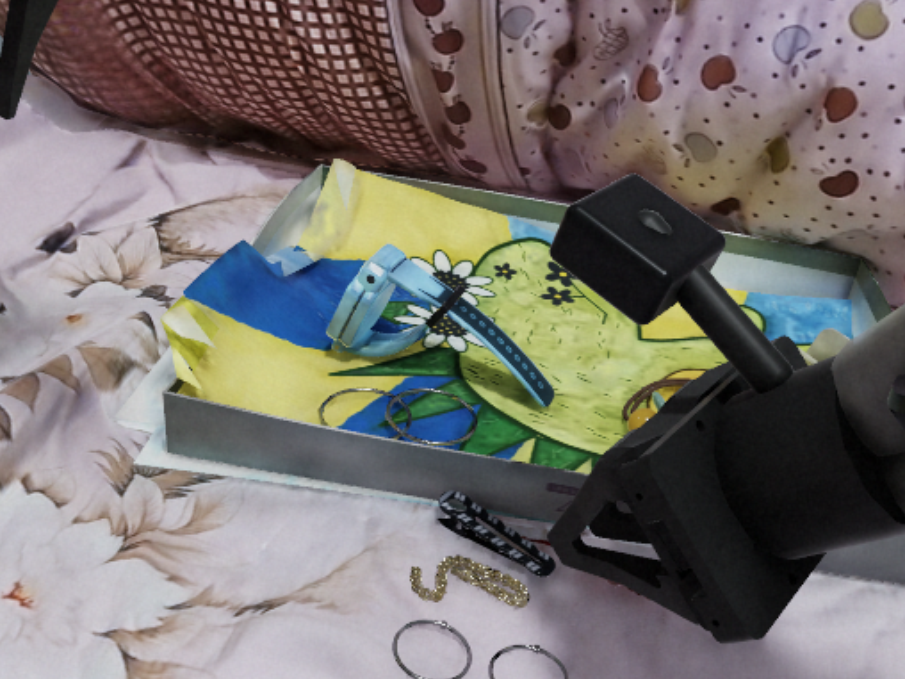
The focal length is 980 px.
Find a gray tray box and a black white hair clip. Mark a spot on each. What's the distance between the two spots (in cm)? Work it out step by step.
Gray tray box: at (554, 490), depth ≈ 43.1 cm
Black white hair clip: at (469, 524), depth ≈ 42.8 cm
Gap in the image plane ≈ 4.0 cm
Depth gap = 43.1 - 42.8 = 0.3 cm
Total distance = √(gap in the image plane² + depth gap²) = √(4.0² + 0.3²) = 4.0 cm
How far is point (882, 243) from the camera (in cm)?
59.9
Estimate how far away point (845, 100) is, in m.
0.538
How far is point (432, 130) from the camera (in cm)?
66.3
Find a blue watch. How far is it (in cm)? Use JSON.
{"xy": [375, 289], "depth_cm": 50.0}
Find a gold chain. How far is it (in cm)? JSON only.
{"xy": [517, 587], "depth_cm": 40.9}
